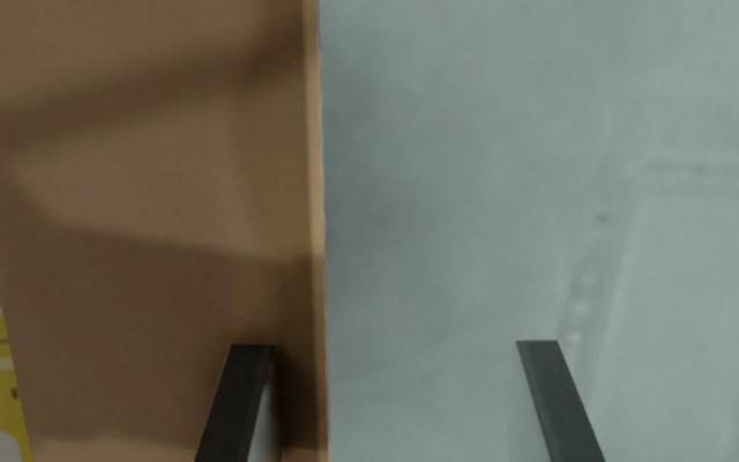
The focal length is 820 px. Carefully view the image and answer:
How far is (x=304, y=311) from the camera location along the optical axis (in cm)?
12.2

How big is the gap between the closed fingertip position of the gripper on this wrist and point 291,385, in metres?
0.017

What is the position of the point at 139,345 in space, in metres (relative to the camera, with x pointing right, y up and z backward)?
(-0.036, -0.018, -0.127)

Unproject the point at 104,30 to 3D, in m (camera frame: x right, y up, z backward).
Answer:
(-0.035, 0.027, -0.109)

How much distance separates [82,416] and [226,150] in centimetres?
5.3

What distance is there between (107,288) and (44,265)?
0.010 metres

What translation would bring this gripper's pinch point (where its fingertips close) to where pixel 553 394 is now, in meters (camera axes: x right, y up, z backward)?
(0.021, 0.004, 0.019)

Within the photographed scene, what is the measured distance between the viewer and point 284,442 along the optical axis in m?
0.132

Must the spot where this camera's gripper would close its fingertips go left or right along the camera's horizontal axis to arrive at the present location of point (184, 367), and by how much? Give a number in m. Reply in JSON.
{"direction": "left", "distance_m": 0.033}

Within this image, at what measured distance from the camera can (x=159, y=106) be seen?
0.367ft

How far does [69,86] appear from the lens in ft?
0.368

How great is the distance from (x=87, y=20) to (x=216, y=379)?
0.057 meters

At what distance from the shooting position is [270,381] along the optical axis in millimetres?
120

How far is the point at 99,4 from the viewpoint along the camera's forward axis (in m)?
0.107

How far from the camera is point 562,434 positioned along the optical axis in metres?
0.103

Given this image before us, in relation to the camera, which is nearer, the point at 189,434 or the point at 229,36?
the point at 229,36

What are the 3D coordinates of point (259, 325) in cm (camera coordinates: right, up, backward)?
(-1.7, -1.4, -12.4)

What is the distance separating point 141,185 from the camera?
0.117m

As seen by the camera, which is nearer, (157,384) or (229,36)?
(229,36)

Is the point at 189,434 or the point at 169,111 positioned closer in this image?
the point at 169,111

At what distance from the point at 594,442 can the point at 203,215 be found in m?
0.061

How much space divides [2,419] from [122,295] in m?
0.088

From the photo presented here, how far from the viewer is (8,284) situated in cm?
12.5
